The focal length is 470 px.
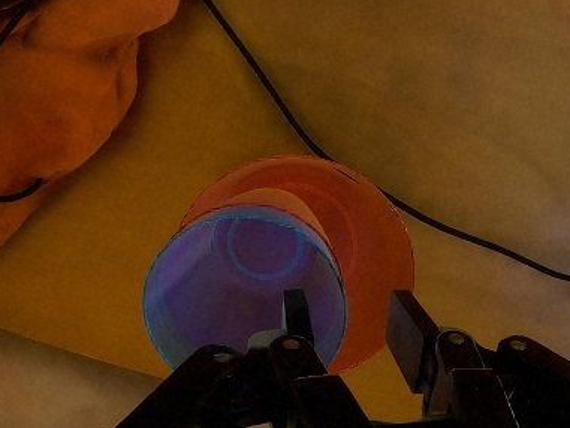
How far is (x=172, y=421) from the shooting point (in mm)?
88

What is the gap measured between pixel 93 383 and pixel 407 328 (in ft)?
0.845

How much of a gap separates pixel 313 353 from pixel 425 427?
0.036 metres

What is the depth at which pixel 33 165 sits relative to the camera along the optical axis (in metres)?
0.218

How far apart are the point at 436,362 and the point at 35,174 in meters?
0.211

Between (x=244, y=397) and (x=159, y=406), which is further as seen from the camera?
(x=244, y=397)

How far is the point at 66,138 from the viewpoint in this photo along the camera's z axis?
217mm

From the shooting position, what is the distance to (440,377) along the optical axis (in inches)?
4.49

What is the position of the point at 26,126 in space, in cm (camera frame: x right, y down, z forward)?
(-11.9, -4.3, 19.3)

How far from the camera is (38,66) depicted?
181 mm

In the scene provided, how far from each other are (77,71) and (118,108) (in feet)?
0.138

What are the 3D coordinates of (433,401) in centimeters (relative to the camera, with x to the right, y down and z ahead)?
(4.2, 5.0, 11.7)

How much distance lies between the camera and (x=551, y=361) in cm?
11.1

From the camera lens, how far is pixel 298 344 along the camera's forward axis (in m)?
0.121

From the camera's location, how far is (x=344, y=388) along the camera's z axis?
95 millimetres
